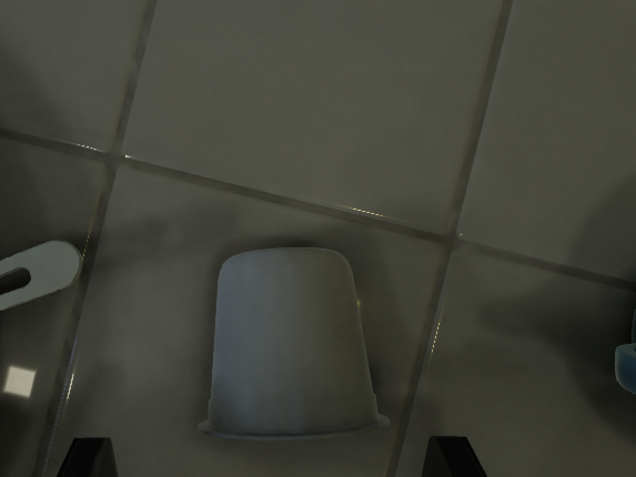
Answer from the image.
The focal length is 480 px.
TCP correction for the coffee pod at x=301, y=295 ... Right by 0.7 centimetres / up by 3.4 centimetres
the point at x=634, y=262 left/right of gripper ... Right
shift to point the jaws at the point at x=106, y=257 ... Left by 5.2 centimetres / up by 2.7 centimetres
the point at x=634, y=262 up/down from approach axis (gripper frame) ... Up by 2.5 centimetres
